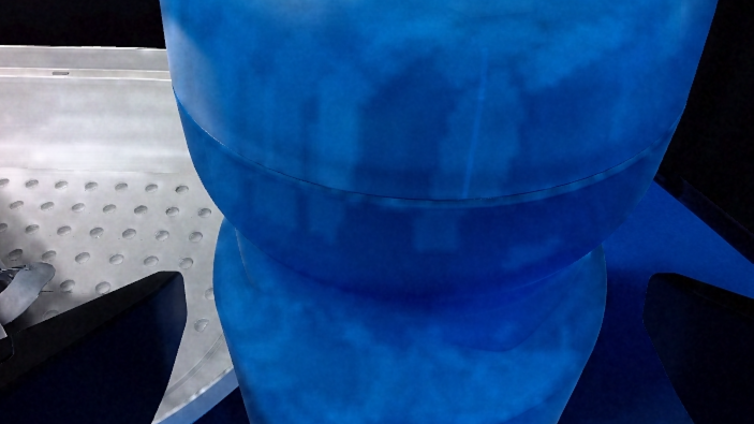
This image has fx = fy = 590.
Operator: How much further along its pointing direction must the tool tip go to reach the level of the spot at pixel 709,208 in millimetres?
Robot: 175 millimeters
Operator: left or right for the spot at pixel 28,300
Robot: Left
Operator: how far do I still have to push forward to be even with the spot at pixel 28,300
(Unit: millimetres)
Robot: 91 millimeters
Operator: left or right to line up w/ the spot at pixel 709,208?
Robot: Right
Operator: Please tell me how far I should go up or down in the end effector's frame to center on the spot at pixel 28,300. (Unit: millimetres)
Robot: 53 millimeters down
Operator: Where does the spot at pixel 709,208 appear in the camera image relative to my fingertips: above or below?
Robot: Above
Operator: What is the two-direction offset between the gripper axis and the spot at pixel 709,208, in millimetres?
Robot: 160 millimeters right, 44 millimeters down
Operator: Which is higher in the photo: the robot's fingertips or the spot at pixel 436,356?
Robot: The robot's fingertips
